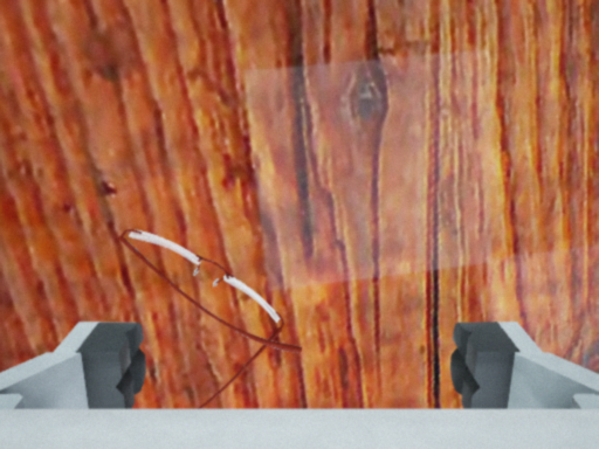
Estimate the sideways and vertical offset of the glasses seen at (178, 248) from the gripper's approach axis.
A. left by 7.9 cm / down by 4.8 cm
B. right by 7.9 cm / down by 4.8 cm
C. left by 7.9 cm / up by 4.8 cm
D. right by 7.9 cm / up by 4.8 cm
A.
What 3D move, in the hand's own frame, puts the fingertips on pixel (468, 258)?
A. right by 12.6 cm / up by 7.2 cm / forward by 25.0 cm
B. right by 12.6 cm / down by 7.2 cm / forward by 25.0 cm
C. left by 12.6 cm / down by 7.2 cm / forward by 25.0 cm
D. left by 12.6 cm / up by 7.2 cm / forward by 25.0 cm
B.
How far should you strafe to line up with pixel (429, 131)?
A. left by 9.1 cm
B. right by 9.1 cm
B.
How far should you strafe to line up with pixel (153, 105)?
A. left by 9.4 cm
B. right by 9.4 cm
A.
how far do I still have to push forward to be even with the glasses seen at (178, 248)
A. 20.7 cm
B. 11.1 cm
A.
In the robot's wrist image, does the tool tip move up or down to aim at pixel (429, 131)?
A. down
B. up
B.
